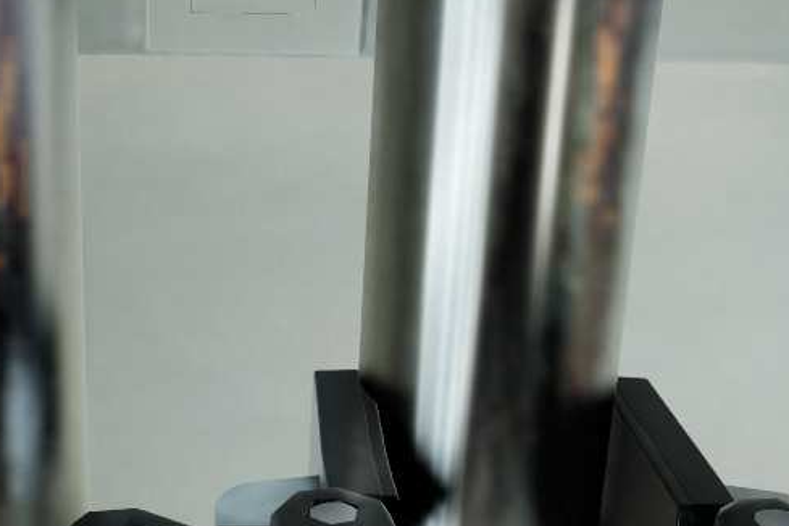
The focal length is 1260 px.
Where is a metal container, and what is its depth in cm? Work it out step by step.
Pixel: (481, 407)
Edge pixels: (363, 277), (627, 288)
Size in pixels = √((627 − 363)² + (288 − 277)²) = 264 px
True size ≈ 3.1 cm
Depth = focal length × true size ÷ size in pixels = 1260 × 3.1 ÷ 264 = 14.8 cm
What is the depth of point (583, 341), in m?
0.144
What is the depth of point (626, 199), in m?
0.142
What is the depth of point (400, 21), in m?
0.139
